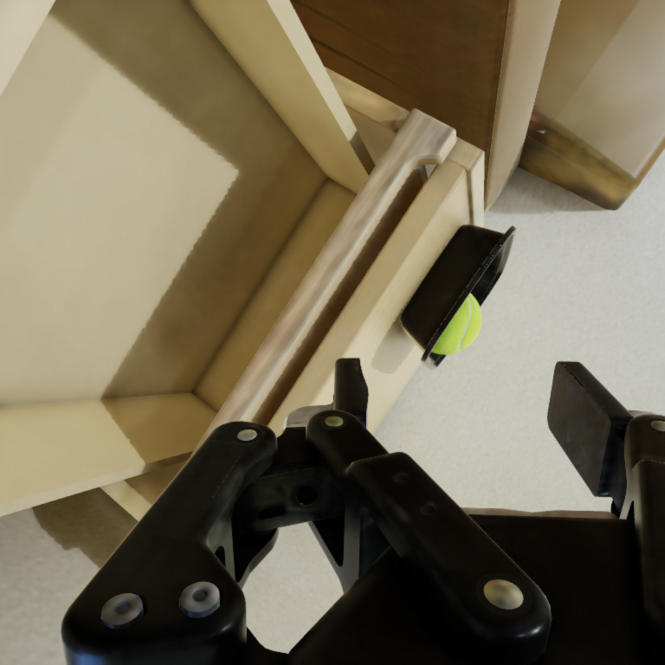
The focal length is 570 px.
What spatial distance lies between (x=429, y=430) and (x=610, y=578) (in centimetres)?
86.9

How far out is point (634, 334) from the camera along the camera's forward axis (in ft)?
2.853

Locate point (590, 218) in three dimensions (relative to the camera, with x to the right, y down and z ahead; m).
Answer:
(0.408, -0.181, 0.898)

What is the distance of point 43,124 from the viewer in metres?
0.314

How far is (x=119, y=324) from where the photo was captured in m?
0.482

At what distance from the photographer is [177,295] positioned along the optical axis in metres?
0.535

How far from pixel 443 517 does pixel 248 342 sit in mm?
598

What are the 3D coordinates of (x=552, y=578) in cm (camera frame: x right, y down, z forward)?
(3.3, 3.6, 8.4)

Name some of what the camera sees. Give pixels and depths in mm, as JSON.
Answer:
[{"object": "black open box", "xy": [448, 277], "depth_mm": 504}]

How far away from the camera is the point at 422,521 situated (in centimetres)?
8.5

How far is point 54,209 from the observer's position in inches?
13.94

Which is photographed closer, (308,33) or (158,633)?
(158,633)

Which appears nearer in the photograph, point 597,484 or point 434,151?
point 597,484

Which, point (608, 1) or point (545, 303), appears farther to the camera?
point (545, 303)

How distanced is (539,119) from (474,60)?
31.2cm

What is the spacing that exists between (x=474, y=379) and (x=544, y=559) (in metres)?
0.860

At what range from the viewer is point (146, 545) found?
0.282 feet

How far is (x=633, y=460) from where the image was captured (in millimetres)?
111
